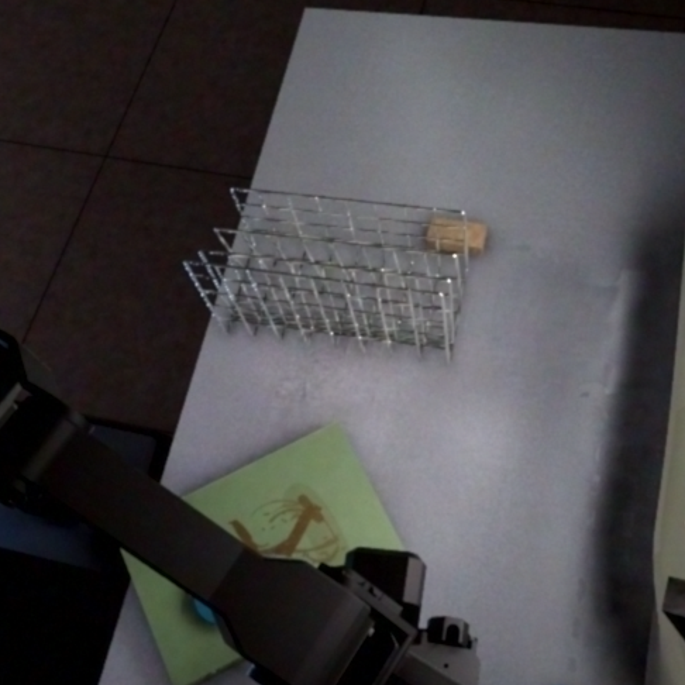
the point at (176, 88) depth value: 2.15 m.
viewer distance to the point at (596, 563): 0.79 m.
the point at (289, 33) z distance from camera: 2.18 m.
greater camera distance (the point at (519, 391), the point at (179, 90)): The point at (179, 90).
